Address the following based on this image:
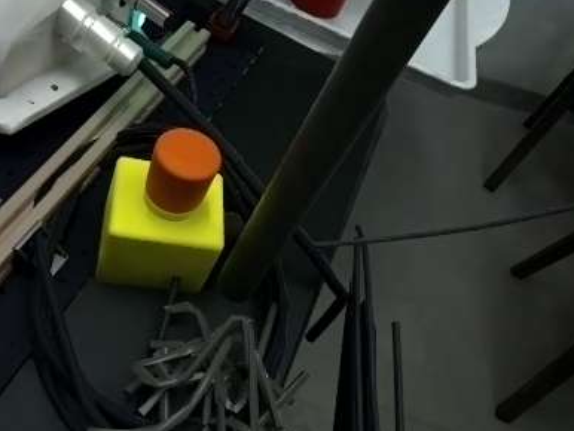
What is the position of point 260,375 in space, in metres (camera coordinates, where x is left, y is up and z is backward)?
(0.016, -0.095, -0.370)

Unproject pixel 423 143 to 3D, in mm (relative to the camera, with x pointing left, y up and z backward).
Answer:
(-431, 231, -1952)

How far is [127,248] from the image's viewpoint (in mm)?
374

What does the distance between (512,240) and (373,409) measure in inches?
60.60

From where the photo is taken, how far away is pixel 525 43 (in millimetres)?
2026

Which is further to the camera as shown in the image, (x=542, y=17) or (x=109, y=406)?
(x=542, y=17)

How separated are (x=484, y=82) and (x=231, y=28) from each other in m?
1.750

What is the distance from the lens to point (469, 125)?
210.5 centimetres

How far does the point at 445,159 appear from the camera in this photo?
1.944 metres

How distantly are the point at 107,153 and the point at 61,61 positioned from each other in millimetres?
75

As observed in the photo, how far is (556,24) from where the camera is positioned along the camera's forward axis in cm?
196.9

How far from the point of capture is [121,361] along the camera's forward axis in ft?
1.243

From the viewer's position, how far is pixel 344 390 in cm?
52.0

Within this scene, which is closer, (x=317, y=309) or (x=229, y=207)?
(x=229, y=207)

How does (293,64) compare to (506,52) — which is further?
(506,52)

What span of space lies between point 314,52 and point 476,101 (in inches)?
67.40

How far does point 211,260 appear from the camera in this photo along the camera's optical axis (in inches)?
15.48
